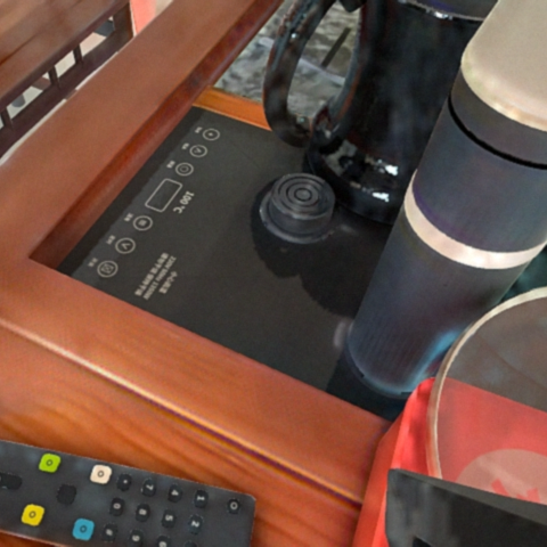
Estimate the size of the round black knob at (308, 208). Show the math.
Real span ~ 5.6 cm
Endpoints: (259, 208), (338, 208)
Span in the image = 338 - 259 = 79 px
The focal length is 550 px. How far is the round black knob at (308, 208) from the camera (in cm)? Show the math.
Distance from the camera = focal length * real span / span in the image = 550 * 5.6 / 79 = 39.0 cm
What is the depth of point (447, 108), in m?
0.19
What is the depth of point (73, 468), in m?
0.25
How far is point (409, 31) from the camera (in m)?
0.30
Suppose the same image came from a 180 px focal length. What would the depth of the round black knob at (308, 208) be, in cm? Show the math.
Distance from the camera = focal length * real span / span in the image = 180 * 5.6 / 79 = 12.8 cm
